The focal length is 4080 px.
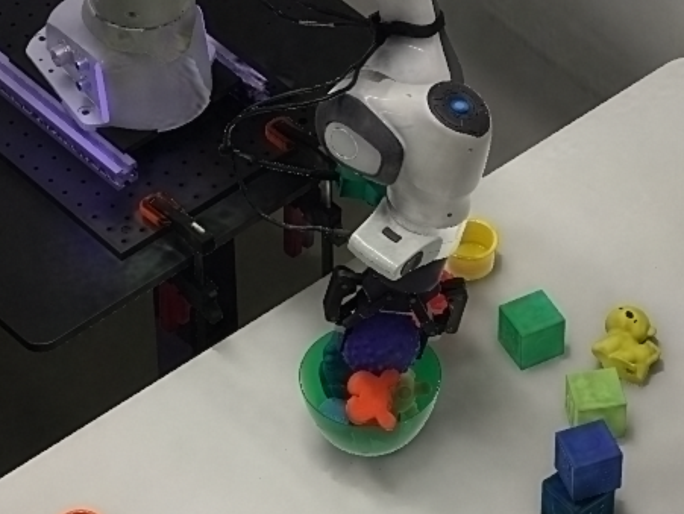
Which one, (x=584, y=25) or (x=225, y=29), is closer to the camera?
(x=225, y=29)

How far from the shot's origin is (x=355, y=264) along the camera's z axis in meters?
4.529

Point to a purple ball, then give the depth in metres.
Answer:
(384, 340), 4.241 metres

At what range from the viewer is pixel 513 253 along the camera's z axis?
4538mm

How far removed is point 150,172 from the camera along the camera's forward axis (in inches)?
175.79

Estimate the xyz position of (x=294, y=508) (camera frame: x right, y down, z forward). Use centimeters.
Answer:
(-4.9, 26.4, 427.9)

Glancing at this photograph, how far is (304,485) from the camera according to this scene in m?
4.301

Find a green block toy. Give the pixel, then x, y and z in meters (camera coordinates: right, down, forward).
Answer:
(519, 332), at (0.190, 0.081, 4.379)

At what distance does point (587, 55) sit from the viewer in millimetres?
4979

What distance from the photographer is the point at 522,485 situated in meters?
4.298

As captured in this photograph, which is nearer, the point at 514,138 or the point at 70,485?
the point at 70,485

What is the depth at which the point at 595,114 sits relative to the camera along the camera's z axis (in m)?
4.694

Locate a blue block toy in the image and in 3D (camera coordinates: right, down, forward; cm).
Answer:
(586,472), at (25.0, 22.0, 418.4)

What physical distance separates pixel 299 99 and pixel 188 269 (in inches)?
10.09

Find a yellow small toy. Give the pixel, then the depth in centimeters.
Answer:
[634, 329], 441.0 centimeters

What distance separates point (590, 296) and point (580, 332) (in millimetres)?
57

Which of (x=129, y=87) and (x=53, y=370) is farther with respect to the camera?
(x=53, y=370)

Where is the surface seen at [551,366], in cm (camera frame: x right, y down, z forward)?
(22.6, 11.8, 441.8)

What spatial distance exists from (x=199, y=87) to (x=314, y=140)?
0.468 feet

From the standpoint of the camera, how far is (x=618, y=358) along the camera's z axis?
14.370 feet

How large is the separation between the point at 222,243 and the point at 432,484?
1.178 ft
